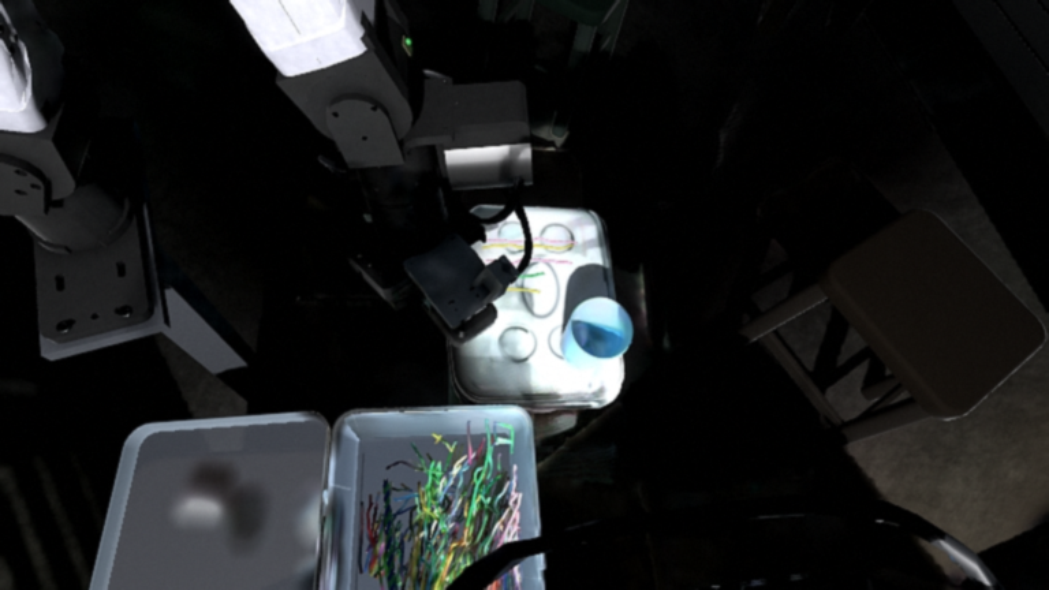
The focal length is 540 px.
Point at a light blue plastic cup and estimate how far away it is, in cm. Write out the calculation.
Position in the image: (605, 320)
Edge pixels: (568, 321), (625, 349)
Size in pixels = sqrt((625 - 568)**2 + (349 - 321)**2) = 64 px
True size ~ 7.2 cm
Distance = focal length * true size / size in pixels = 540 * 7.2 / 64 = 60.8 cm
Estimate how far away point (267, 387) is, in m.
0.827
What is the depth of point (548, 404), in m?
0.684
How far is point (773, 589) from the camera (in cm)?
20.9
